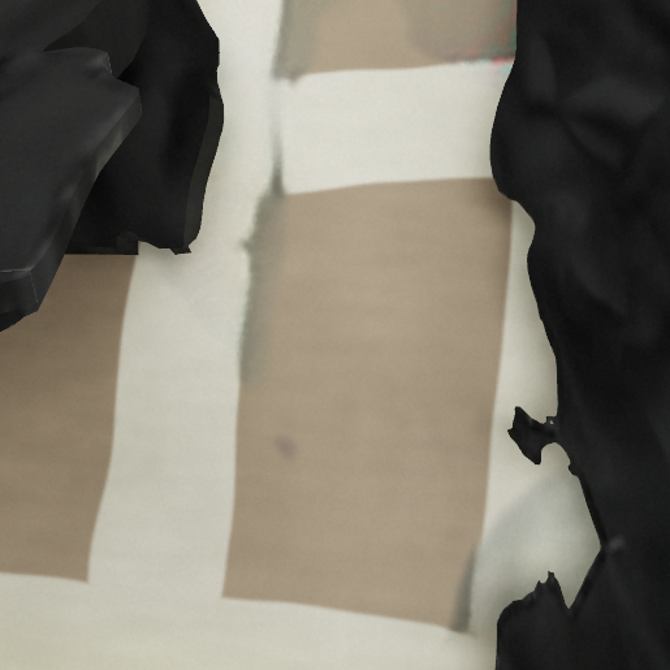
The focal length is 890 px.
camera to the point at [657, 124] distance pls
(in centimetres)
29.9 cm
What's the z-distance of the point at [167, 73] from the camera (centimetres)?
29.7 cm
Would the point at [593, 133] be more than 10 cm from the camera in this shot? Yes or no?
yes
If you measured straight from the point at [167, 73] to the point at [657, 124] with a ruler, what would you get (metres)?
0.163 m
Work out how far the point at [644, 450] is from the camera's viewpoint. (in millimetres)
281 mm
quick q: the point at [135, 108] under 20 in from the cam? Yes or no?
yes
